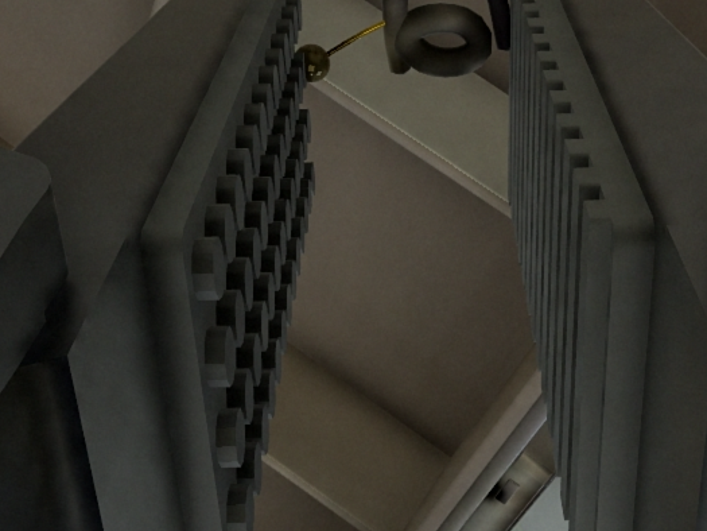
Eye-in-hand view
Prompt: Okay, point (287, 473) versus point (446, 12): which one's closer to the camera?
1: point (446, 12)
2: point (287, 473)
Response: 1

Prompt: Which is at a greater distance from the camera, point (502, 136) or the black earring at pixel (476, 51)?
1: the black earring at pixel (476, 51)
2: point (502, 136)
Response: 2

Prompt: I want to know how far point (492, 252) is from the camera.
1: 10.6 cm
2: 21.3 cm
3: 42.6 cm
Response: 2

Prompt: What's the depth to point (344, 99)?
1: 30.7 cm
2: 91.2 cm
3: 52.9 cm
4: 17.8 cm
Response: 4

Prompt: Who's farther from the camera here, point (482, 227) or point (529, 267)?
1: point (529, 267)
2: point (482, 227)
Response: 2

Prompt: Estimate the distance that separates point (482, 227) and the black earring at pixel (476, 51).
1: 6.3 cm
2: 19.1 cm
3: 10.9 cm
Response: 3

